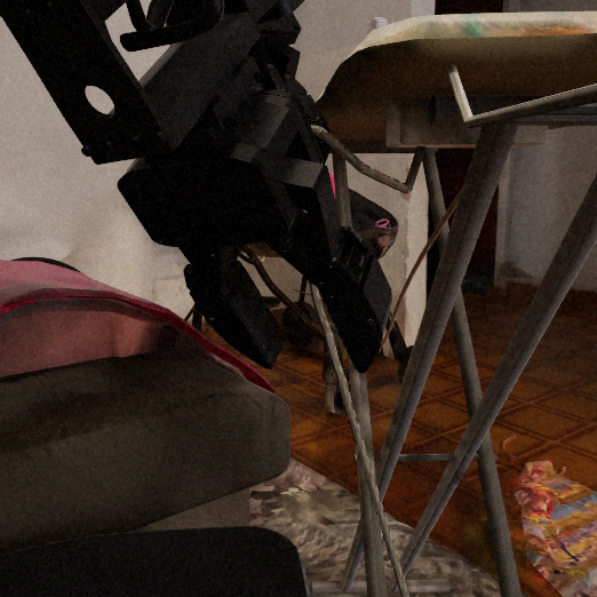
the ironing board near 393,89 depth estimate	323 millimetres
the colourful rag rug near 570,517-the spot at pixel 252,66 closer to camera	The spot at pixel 252,66
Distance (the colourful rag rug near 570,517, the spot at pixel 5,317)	1169 millimetres
